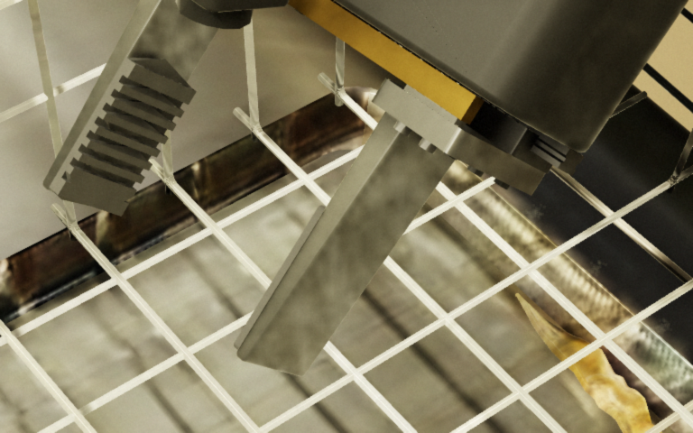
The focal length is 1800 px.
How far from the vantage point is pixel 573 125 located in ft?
1.26

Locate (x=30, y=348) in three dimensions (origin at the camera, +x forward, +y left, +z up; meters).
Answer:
(0.771, 0.136, -0.057)

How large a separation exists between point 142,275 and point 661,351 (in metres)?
0.23

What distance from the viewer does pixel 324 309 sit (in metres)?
0.41

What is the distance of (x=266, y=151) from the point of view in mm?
842

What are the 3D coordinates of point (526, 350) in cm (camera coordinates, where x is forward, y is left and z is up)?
(78.7, -7.9, -5.9)

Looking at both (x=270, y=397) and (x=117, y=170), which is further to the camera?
(x=270, y=397)

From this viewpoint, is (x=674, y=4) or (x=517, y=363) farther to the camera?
(x=517, y=363)

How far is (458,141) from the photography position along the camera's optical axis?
375 mm

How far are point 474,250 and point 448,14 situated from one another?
451mm

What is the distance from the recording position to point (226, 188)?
0.83 m

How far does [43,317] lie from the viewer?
0.71m

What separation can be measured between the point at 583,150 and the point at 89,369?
16.30 inches

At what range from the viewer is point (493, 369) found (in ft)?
2.34

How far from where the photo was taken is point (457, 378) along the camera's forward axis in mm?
775

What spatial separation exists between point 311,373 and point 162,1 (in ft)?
1.16

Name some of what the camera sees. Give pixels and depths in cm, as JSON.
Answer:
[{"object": "wire dish rack", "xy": [545, 418], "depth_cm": 69.7}]

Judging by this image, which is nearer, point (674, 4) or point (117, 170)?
point (674, 4)
